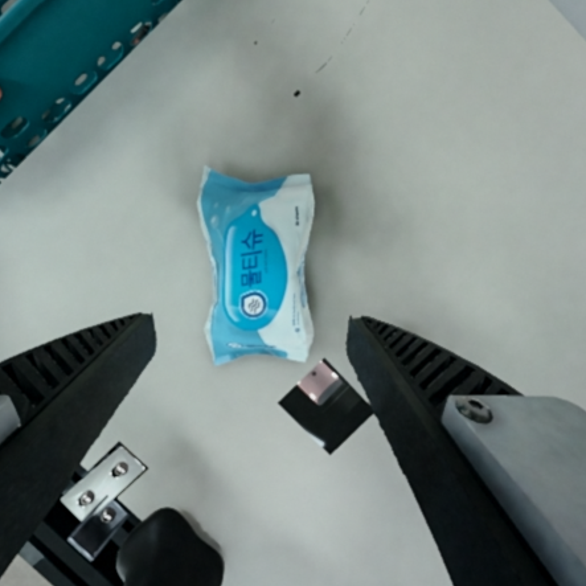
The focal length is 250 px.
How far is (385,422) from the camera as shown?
3.41 inches

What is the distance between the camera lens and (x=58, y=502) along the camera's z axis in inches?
9.97

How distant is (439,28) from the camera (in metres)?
0.22

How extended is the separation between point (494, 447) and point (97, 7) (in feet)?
1.05

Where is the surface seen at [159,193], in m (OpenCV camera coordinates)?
(-0.121, -0.092, 0.206)

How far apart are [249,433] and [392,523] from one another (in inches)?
6.28

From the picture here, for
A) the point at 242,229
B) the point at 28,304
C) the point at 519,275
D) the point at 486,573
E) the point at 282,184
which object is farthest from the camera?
the point at 519,275

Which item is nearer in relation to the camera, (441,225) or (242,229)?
(242,229)

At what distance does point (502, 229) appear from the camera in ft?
0.78

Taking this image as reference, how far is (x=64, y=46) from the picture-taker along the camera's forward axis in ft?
0.52

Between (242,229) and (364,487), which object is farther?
(364,487)

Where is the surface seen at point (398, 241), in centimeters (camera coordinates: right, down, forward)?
(9.4, -5.1, 23.0)

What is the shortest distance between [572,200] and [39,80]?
46.4cm

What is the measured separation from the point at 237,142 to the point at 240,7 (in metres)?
0.12

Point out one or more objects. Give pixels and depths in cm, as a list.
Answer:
- teal basket (8, 81): 15.1 cm
- light blue packet (261, 312): 16.7 cm

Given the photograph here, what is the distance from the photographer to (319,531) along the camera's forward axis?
0.25 meters

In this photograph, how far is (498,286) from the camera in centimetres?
24.3

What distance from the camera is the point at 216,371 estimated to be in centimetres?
22.5
